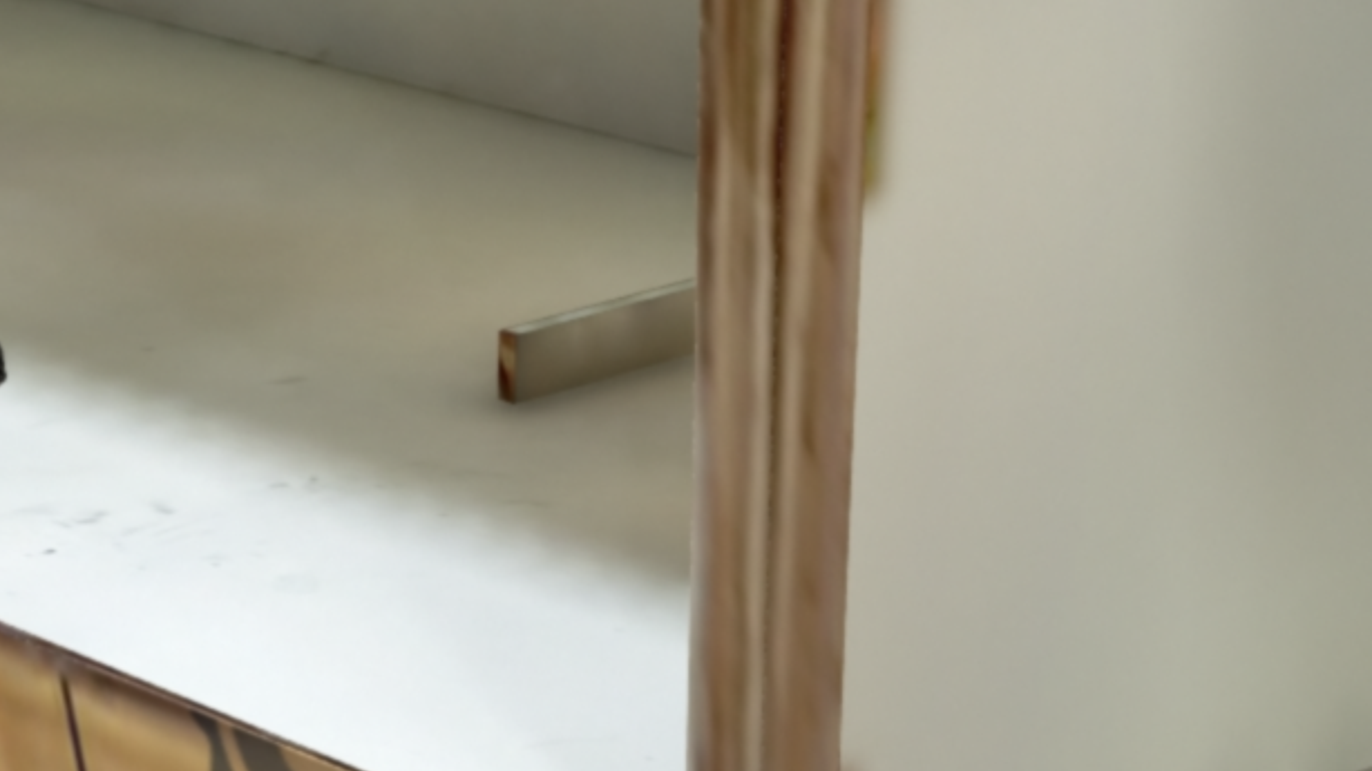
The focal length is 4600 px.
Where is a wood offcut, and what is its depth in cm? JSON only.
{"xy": [599, 327], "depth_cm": 129.8}
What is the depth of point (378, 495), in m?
1.198
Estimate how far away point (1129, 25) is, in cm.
89.7
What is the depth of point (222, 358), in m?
1.319
